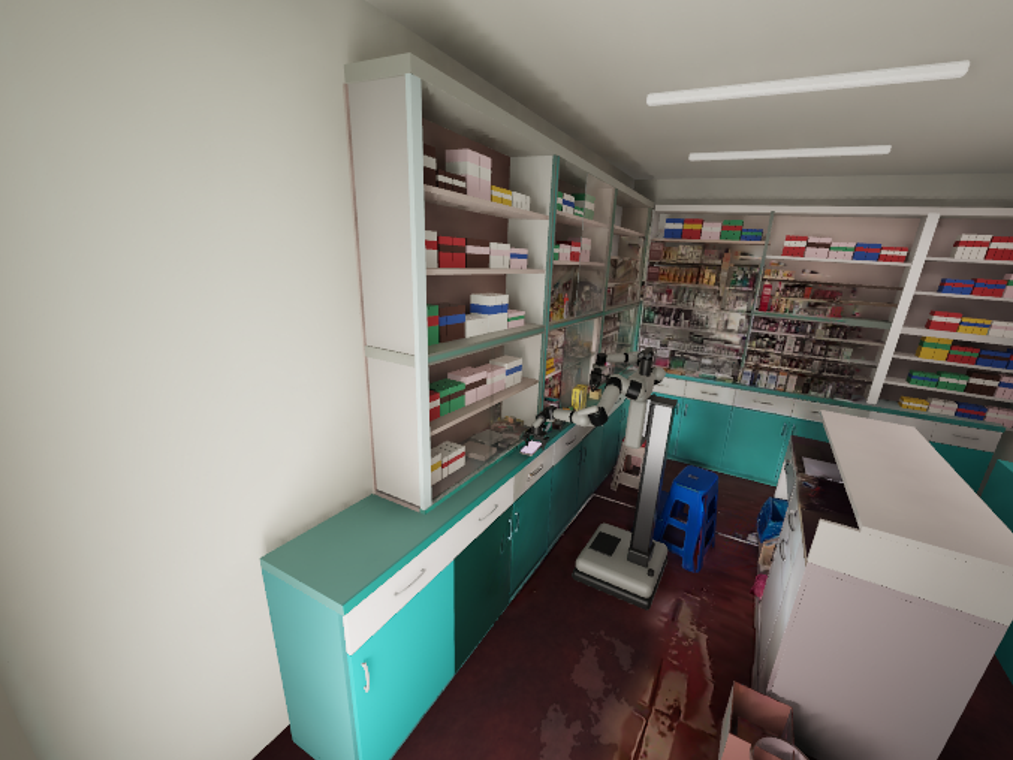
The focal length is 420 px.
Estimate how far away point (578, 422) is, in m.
2.027
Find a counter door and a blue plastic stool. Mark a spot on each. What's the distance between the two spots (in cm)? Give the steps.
Counter door: pixel (406, 657), depth ≈ 158.5 cm
Blue plastic stool: pixel (702, 503), depth ≈ 268.1 cm
Gap across the image ≈ 156.5 cm
Depth gap = 268.1 − 158.5 = 109.6 cm
Distance = √(gap across the image² + depth gap²) = √(156.5² + 109.6²) = 191.1 cm
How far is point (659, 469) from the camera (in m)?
2.324
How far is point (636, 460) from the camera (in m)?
3.957
